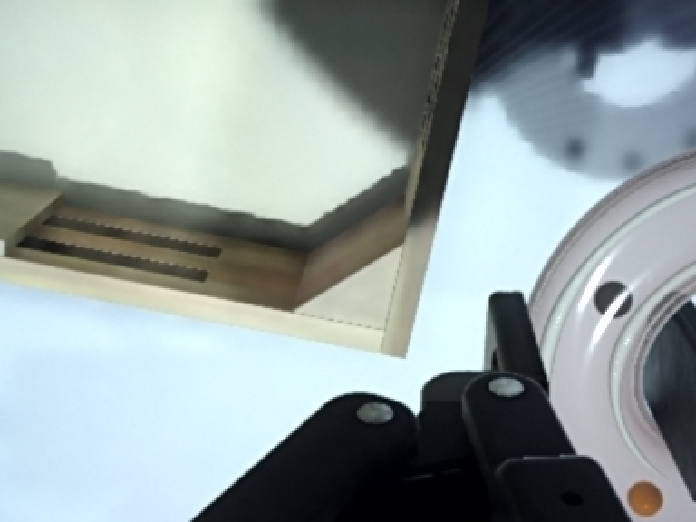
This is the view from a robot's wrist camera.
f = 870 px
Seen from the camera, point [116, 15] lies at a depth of 11.1 in.
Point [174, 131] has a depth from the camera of 11.6 in.
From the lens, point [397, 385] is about 13.0 in away.
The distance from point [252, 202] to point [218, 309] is 2.0 in.
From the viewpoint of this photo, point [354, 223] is 11.9 in away.
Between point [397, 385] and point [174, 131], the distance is 4.9 in.
